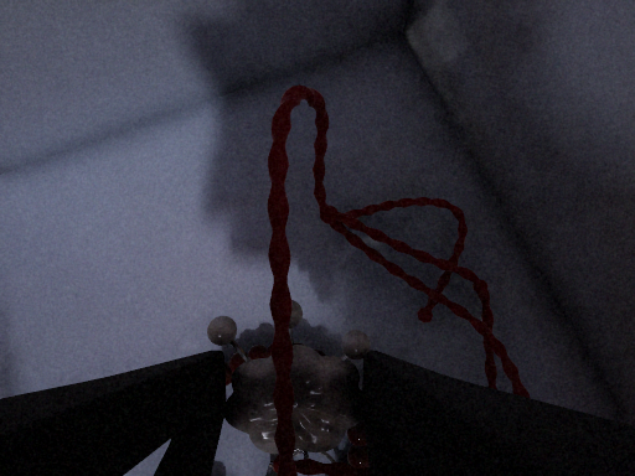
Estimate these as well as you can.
Input: What's the length of the vector from the red cord necklace seen at (263, 394) to the spot at (239, 441)?
Output: 58 mm
Input: Quick one: depth of the red cord necklace seen at (263, 394)?
Output: 72 mm
Input: Estimate the true distance between the spot at (8, 284) and the spot at (530, 96).
Output: 186 mm
Input: The spot at (99, 228) nearer to the lens than the spot at (604, 241)?
Output: no
Input: distance the spot at (236, 22) and the spot at (604, 241)
Output: 133 mm
Input: Next, the distance between the spot at (83, 220) and the spot at (99, 228).
Output: 7 mm
Input: Less than 56 mm between the lens and the spot at (236, 22)?
Output: no
